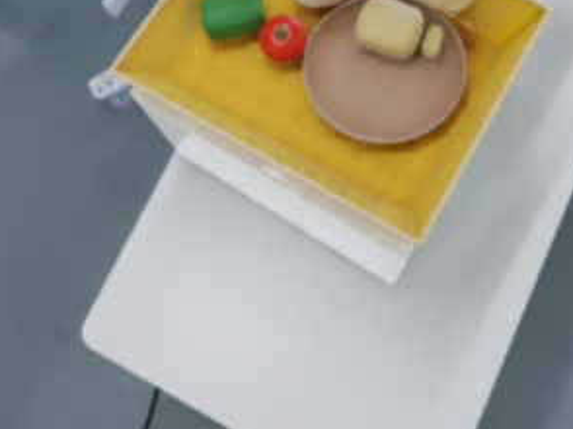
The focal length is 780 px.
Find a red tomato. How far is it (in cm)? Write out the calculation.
Pixel: (277, 41)
Edge pixels: (259, 39), (307, 39)
Size in pixels = 307 − 259 = 48 px
Actual size ≈ 6.0 cm
Distance = focal length × actual size ÷ size in pixels = 780 × 6.0 ÷ 48 = 97.5 cm
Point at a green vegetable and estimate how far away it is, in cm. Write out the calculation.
Pixel: (227, 12)
Edge pixels: (201, 15), (262, 3)
Size in pixels = √((262 − 201)² + (15 − 3)²) = 62 px
Actual size ≈ 8.0 cm
Distance = focal length × actual size ÷ size in pixels = 780 × 8.0 ÷ 62 = 100.6 cm
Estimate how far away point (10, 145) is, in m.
2.23
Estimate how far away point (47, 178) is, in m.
2.18
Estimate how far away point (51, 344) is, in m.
2.04
